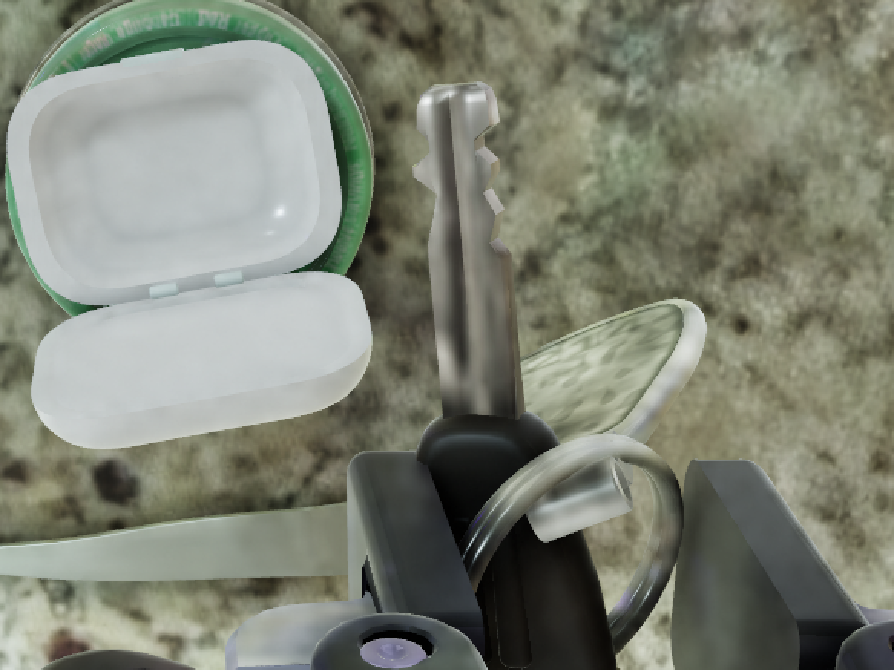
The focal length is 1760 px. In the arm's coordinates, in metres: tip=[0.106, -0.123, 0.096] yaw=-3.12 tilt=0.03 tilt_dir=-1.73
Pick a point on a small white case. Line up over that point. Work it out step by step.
Small white case: pixel (178, 155)
Going straight down, the gripper lands at: (372, 177)
Gap right in the picture ≈ -0.039 m
Gap up in the picture ≈ 0.008 m
Picture right, in the arm's axes = (cos(yaw), sin(yaw)) = (cos(-3.12), sin(-3.12)) = (-1.000, -0.022)
Picture up, in the arm's axes = (-sin(yaw), cos(yaw)) = (0.022, -1.000)
Move = gap right * picture right + gap up * picture up = -0.039 * (-1.000, -0.022) + 0.008 * (0.022, -1.000) = (0.039, -0.007) m
Goal = tip + move = (0.106, -0.123) + (0.039, -0.007) = (0.145, -0.130) m
Length of the move = sqrt(0.039^2 + (-0.007)^2) = 0.040 m
Lined up to begin with (within 0.02 m)? 0.040 >= 0.02, so no
